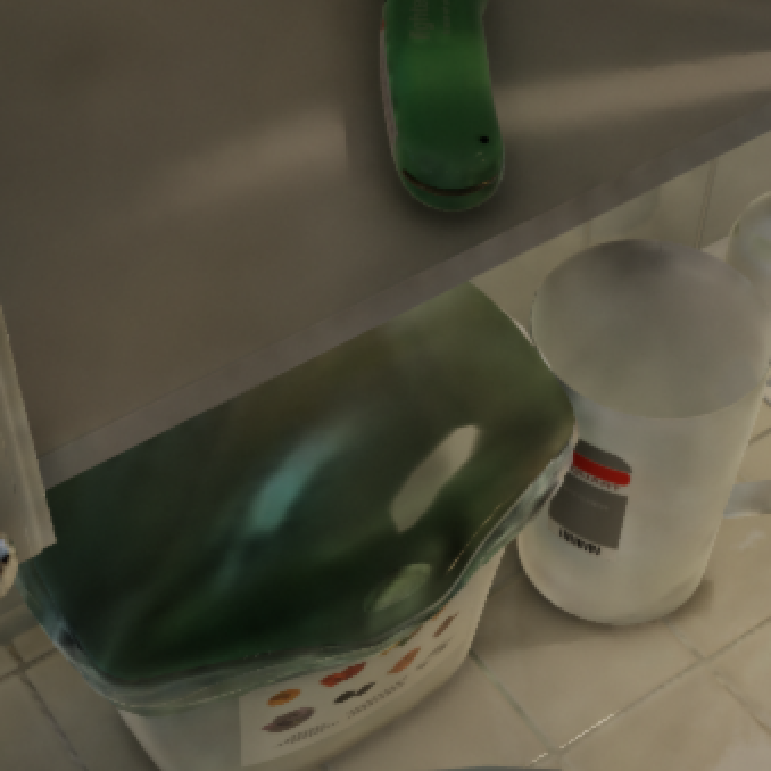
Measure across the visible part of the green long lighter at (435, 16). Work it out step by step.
Physical span: about 3.4 cm
Endpoints: (382, 18), (481, 16)
Span in pixels = sqrt((481 - 382)^2 + (18 - 16)^2) = 99 px
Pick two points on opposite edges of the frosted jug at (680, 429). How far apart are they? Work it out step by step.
Physical span: about 22.3 cm
Endpoints: (673, 609), (689, 245)
Span in pixels = sqrt((689 - 673)^2 + (609 - 245)^2) = 364 px
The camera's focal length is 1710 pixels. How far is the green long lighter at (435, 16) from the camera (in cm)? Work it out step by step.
Depth = focal length * physical span / span in pixels = 1710 * 3.4 / 99 = 58.7 cm
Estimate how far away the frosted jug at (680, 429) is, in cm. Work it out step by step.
Depth = focal length * physical span / span in pixels = 1710 * 22.3 / 364 = 104.8 cm
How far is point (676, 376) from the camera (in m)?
1.026
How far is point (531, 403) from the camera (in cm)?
87.5
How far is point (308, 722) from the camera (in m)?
0.893
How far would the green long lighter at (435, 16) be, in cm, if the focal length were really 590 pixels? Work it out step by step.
Depth = focal length * physical span / span in pixels = 590 * 3.4 / 99 = 20.3 cm
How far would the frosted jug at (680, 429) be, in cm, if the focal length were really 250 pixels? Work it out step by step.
Depth = focal length * physical span / span in pixels = 250 * 22.3 / 364 = 15.3 cm
